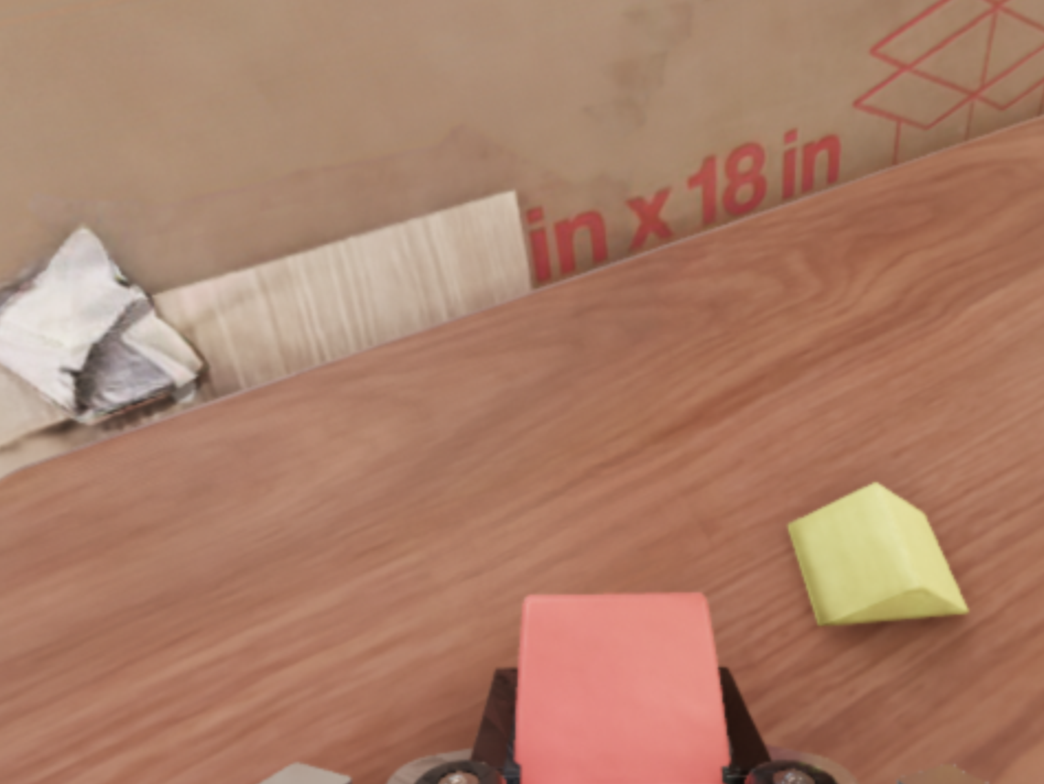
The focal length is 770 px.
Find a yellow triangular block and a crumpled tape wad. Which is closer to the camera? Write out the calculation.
Yellow triangular block: at (879, 580), depth: about 19.0 cm
Crumpled tape wad: at (95, 338), depth: about 23.6 cm
Compare the depths: 19.0 < 23.6
Answer: yellow triangular block
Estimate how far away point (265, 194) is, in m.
0.250
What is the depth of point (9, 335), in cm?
22.7
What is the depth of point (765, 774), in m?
0.096
